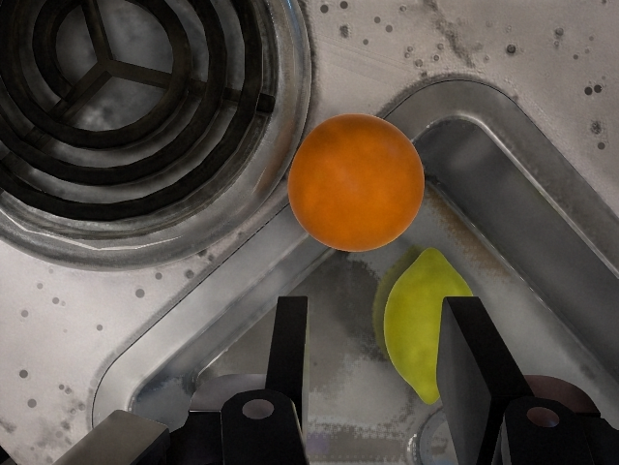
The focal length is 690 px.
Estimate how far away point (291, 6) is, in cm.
23.0
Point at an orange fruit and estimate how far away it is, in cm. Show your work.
Position in the image: (354, 192)
Opposite edges: (326, 244), (387, 122)
Size in pixels = sqrt((387 - 326)^2 + (244 - 122)^2) = 136 px
Actual size ≈ 4.1 cm
Distance = focal length * actual size / size in pixels = 690 * 4.1 / 136 = 20.8 cm
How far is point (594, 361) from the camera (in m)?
0.304
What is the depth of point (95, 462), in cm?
9.4
